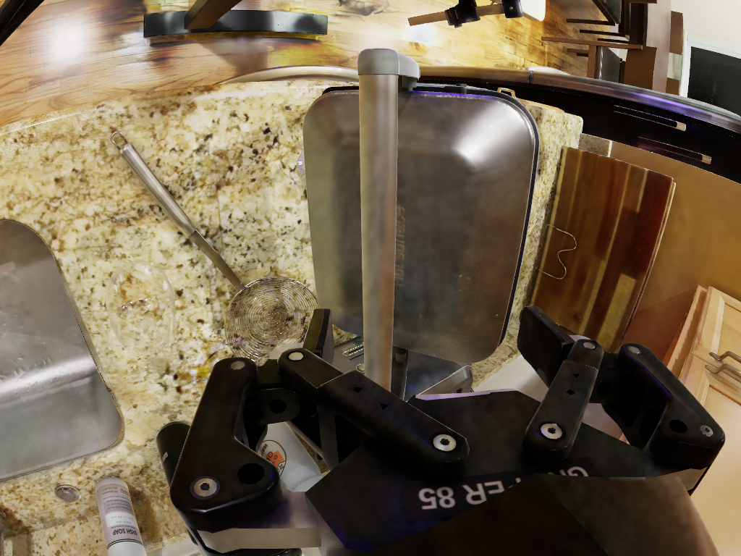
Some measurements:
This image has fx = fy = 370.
**How far away does point (x=446, y=166) sit from the point where this was shot (cm)? A rough figure will do.**
28 cm

**The wire skimmer seen at (x=155, y=190): nearer than 77 cm to the end effector's fingertips? Return a boolean.**
true

**To point directly at the sandwich maker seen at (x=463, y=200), which way does the arm need to shift in the wrist camera view, upward or downward?**
up

**What left-right and up-down translation of the end effector aligns it with the drinking glass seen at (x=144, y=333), leaving depth alone (cm)? A rough figure will do.**
29 cm to the left / 11 cm down

**Measure how far point (x=530, y=203) sits above or below the gripper's centerline in the wrist view. Answer in cm. A rough figure will do.**
3 cm up

**What's the forward offset of the sandwich maker from the fingertips along the tool axis (cm)? A rough figure will do.**
14 cm

**How long is a straight line from the fingertips to point (x=433, y=369) (cm)? A rough figure will do.**
43 cm

**wrist cam: point (x=446, y=166) above or below the jaws' center line, how far
Answer in cm. A rough figure will do.**
6 cm up

